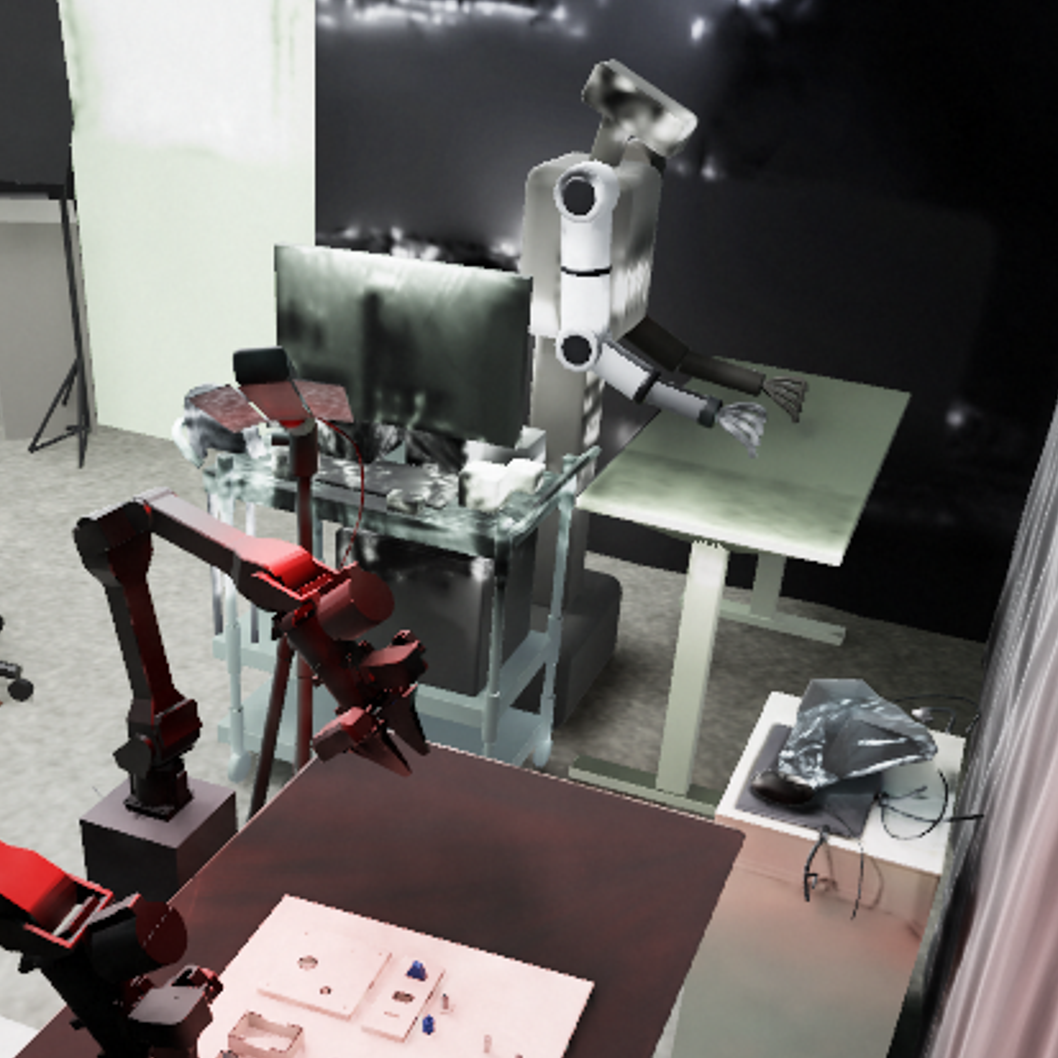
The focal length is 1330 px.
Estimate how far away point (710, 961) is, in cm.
224.1
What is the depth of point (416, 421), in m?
2.679
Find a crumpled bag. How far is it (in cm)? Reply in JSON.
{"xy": [833, 728], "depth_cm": 223.4}
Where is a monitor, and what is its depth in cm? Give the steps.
Location: (464, 321)
Endpoints: (387, 424), (409, 259)
Size in the image = sqrt((409 - 387)**2 + (424 - 259)**2) = 166 px
Real size ~ 33.2 cm
Distance from the camera = focal length * real size / size in the image = 1330 * 33.2 / 166 = 266.0 cm
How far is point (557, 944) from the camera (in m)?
1.567
